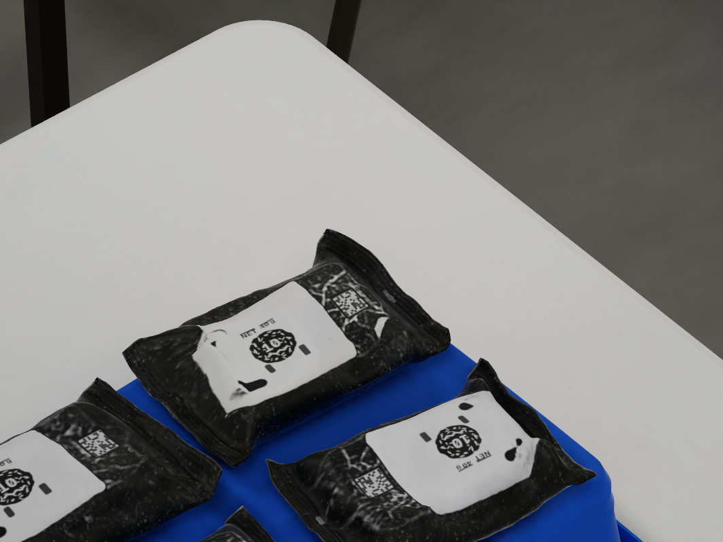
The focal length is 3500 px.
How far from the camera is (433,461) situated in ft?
5.182

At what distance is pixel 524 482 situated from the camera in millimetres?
1582

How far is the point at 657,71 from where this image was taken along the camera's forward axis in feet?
10.128

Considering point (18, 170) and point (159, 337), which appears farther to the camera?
point (18, 170)

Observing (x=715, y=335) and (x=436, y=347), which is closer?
(x=436, y=347)

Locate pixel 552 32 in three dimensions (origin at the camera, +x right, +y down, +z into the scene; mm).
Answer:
(170, -213, 3122)

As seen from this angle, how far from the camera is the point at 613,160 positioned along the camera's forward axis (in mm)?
3004

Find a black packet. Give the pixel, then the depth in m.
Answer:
[423,484], 1.570 m

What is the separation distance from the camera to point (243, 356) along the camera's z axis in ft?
5.338

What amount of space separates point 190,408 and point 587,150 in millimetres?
1427

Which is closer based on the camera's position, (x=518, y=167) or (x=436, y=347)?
(x=436, y=347)

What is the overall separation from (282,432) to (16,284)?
0.248 metres

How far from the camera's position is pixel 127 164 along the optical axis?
188.5 cm

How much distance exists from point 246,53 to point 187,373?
366 mm

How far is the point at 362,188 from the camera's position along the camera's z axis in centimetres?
187.6

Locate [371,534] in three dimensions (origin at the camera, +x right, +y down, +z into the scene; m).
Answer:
(0.005, 0.117, 1.554)

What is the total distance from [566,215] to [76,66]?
18.13 inches

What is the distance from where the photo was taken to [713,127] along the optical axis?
303.6 cm
